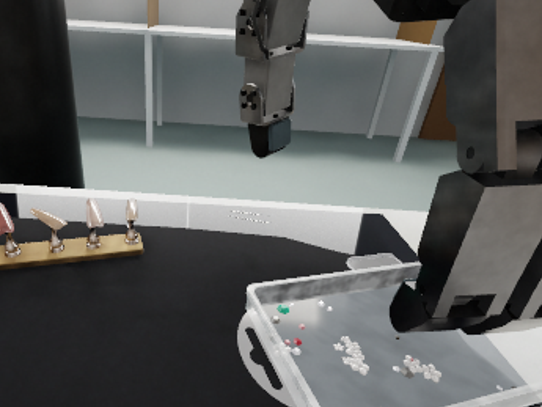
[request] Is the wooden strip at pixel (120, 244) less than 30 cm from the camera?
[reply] yes
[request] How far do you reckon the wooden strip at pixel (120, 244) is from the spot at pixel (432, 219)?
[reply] About 17.9 cm apart.
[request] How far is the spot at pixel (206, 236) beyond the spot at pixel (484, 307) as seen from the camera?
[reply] It's 10.3 cm deeper.
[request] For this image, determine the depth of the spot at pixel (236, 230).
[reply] It's 28.2 cm away.
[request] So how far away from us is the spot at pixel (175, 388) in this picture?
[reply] Estimated at 15.4 cm.
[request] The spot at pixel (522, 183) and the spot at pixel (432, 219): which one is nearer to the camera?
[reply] The spot at pixel (522, 183), I think.
